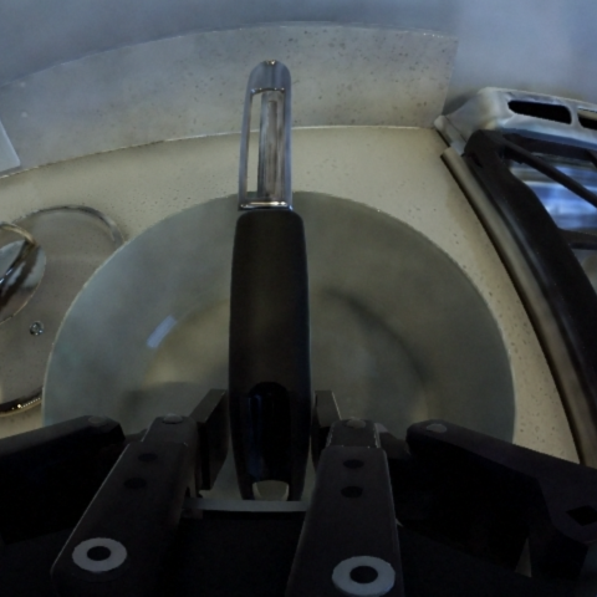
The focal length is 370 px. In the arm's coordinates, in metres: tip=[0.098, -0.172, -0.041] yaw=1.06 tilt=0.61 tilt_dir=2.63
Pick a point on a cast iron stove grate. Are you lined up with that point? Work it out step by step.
Cast iron stove grate: at (532, 215)
Where the gripper would land, going straight down: (275, 441)
Offset right in the picture ≈ 0.167 m
Offset up in the picture ≈ 0.125 m
Picture right, in the arm's axes = (cos(yaw), sin(yaw)) = (cos(1.06), sin(1.06)) = (0.489, 0.872)
Picture up, in the arm's axes = (-sin(yaw), cos(yaw)) = (-0.872, 0.489)
Move = offset right × picture right + offset up × picture up = 0.167 × (0.489, 0.872) + 0.125 × (-0.872, 0.489) = (-0.027, 0.207) m
New position = tip + move = (0.098, -0.172) + (-0.027, 0.207) = (0.071, 0.035) m
Distance to move = √((-0.027)² + 0.207²) = 0.209 m
Lined up (within 0.02 m)? 0.209 ≥ 0.02, so no
